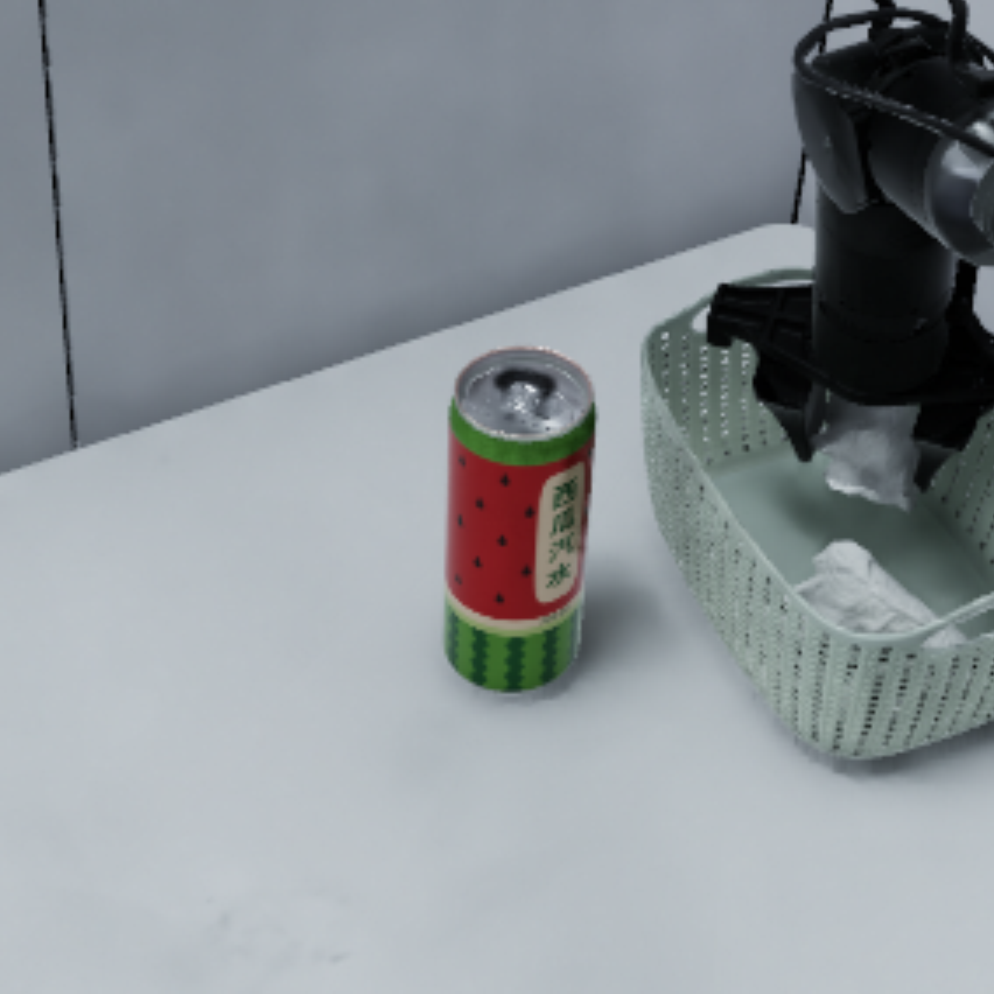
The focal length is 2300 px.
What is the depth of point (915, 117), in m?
0.738
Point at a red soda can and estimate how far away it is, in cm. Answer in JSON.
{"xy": [530, 519], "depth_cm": 88.7}
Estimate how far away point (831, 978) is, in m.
0.859
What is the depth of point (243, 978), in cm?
83.0
